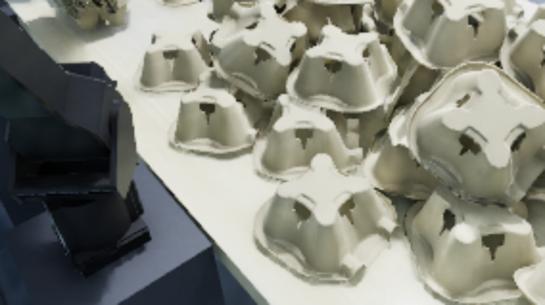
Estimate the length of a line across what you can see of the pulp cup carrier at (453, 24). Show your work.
Physical size ≈ 9.9 cm
Edge pixels: (401, 38), (506, 12)
Apparent size = √((506 − 401)² + (38 − 12)²) = 108 px
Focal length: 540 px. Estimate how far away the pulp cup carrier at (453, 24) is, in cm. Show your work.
Distance from the camera = focal length × physical size / apparent size = 540 × 9.9 / 108 = 49.5 cm
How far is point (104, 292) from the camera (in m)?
0.439
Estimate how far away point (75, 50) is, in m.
0.759
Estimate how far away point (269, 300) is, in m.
0.424
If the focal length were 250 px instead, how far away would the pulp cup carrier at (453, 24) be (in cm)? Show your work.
Distance from the camera = focal length × physical size / apparent size = 250 × 9.9 / 108 = 22.9 cm
